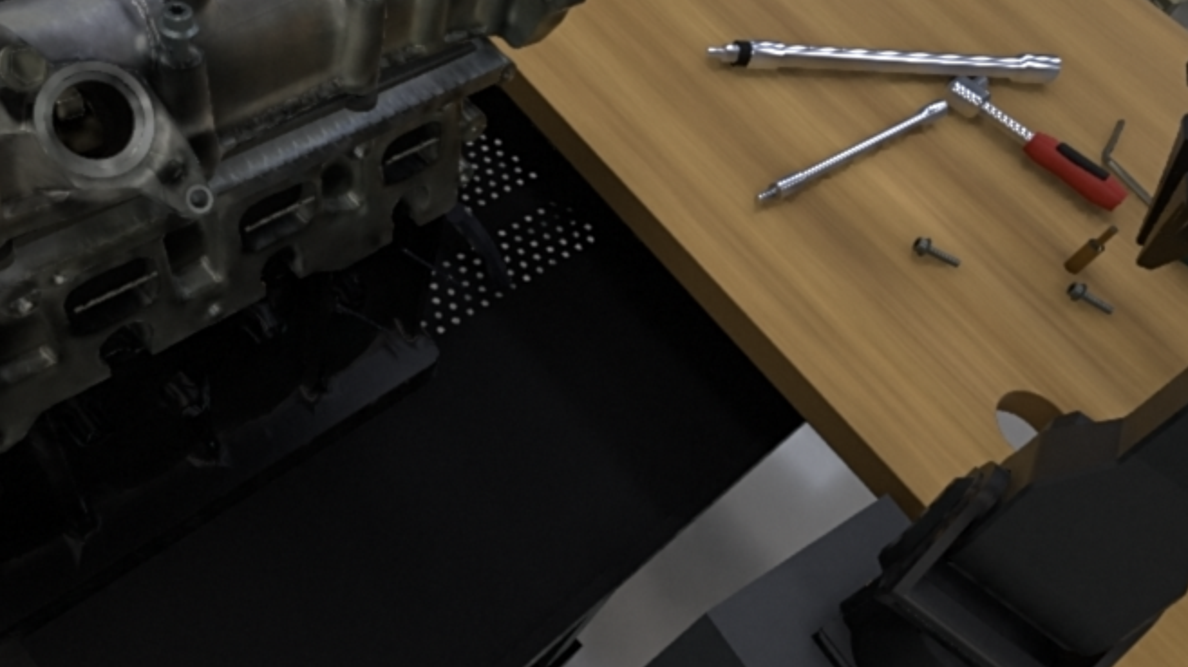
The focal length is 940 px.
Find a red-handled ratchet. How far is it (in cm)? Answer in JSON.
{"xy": [1051, 149], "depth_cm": 68.4}
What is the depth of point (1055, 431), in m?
0.390
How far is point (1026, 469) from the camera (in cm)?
38.1
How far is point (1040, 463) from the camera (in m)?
0.374
